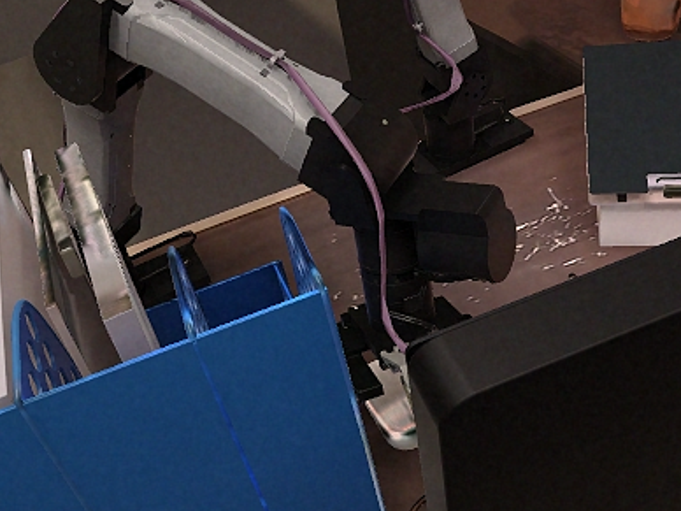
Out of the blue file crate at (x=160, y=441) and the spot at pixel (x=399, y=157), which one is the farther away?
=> The spot at pixel (x=399, y=157), it's more distant.
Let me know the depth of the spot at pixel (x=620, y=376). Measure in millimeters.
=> I'd estimate 285 millimeters.
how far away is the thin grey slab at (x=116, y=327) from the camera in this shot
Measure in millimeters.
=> Maybe 492 millimeters.
